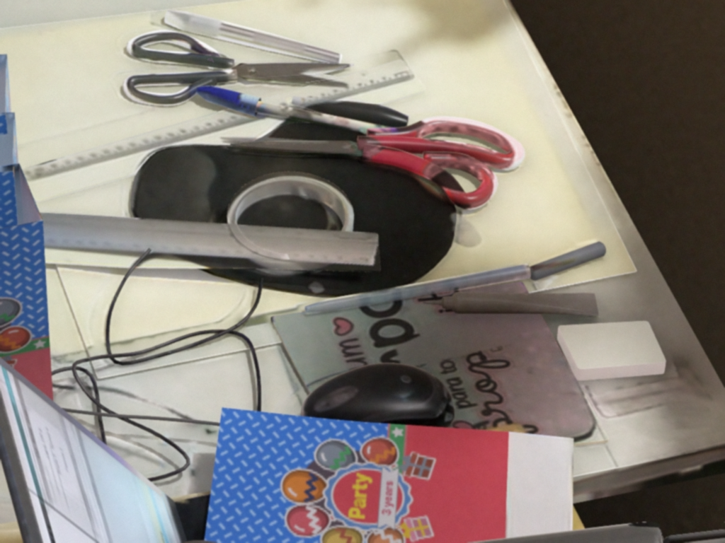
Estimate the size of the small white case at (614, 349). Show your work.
Actual span ≈ 6.6 cm
Opposite edges: (563, 353), (659, 347)
Apparent span = √((659 - 563)² + (353 - 347)²) = 96 px
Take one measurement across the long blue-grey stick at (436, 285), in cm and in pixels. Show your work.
Actual span ≈ 16.3 cm
Opposite edges: (304, 308), (530, 270)
Apparent span = √((530 - 304)² + (308 - 270)²) = 229 px
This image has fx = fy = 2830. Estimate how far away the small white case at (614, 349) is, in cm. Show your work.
Depth = focal length × actual span / apparent span = 2830 × 6.6 / 96 = 194.6 cm
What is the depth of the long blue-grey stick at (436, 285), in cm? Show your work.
Depth = focal length × actual span / apparent span = 2830 × 16.3 / 229 = 201.4 cm
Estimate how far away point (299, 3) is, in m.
2.21
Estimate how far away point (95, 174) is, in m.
2.06
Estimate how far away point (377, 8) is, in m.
2.21
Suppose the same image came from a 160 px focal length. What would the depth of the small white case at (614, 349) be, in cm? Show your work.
Depth = focal length × actual span / apparent span = 160 × 6.6 / 96 = 11.0 cm
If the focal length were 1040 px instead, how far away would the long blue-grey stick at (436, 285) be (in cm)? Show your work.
Depth = focal length × actual span / apparent span = 1040 × 16.3 / 229 = 74.0 cm
